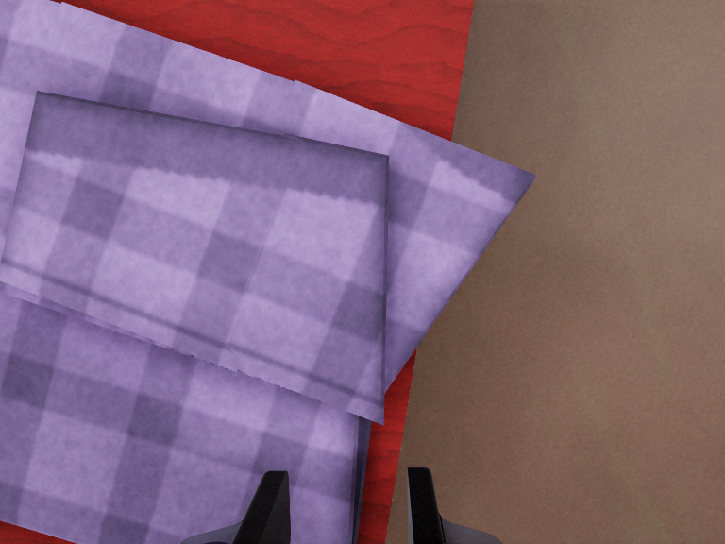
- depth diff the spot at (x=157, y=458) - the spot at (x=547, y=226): -75 millimetres
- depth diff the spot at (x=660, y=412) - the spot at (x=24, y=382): 85 millimetres
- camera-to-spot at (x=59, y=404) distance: 174 millimetres
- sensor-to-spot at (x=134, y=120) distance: 157 millimetres
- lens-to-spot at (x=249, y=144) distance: 157 millimetres
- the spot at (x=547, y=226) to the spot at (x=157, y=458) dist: 179 millimetres
